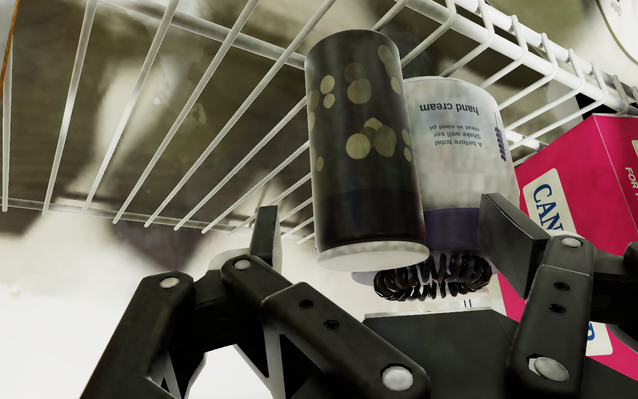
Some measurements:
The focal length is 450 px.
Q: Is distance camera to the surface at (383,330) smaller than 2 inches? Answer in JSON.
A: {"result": false}
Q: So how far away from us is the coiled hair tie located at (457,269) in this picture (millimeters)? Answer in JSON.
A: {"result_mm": 184}
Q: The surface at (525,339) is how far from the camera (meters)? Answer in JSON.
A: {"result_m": 0.08}
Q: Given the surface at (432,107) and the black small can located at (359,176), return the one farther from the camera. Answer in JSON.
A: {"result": "surface at (432,107)"}
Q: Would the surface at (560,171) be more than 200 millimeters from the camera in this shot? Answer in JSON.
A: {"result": true}
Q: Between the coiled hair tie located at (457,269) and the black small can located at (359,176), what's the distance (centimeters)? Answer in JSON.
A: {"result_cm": 6}
